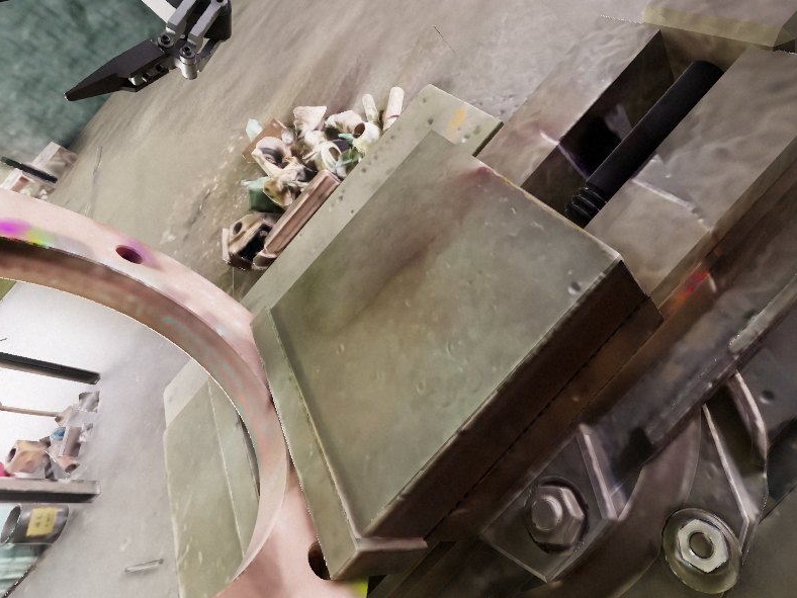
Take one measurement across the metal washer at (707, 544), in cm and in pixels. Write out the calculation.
Real size ≈ 3.5 cm
Opposite edges: (676, 576), (727, 525)
Size in pixels = sqrt((727 - 676)^2 + (576 - 525)^2) = 72 px
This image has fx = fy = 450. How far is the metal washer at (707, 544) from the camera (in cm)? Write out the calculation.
Depth = focal length * real size / size in pixels = 450 * 3.5 / 72 = 21.9 cm
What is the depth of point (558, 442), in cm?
22.9
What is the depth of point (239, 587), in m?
0.150
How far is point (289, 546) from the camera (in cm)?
17.7
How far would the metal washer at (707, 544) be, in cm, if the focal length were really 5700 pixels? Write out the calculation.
Depth = focal length * real size / size in pixels = 5700 * 3.5 / 72 = 277.1 cm
